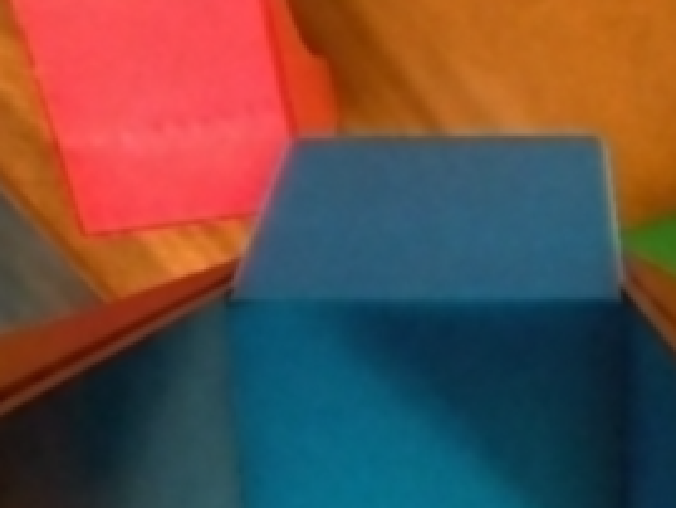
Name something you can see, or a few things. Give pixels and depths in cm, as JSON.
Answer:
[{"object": "blue cube", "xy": [441, 295], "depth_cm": 10.0}]

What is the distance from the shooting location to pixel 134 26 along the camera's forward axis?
0.171 meters

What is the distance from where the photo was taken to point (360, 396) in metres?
0.105

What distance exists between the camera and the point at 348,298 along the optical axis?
0.332 feet

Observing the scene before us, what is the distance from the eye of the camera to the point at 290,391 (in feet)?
0.344

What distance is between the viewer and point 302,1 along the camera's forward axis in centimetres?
20.0

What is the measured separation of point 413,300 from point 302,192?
0.066 feet

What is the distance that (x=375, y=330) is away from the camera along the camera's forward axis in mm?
102

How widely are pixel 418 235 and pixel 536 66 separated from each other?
3.88 inches

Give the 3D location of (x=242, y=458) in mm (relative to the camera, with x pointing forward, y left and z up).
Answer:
(108, 7, -15)

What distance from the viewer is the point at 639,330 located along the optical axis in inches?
3.54

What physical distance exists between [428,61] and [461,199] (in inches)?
3.63

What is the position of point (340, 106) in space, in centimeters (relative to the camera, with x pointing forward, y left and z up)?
(20.7, 0.0, 2.2)

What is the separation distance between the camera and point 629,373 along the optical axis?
97 millimetres
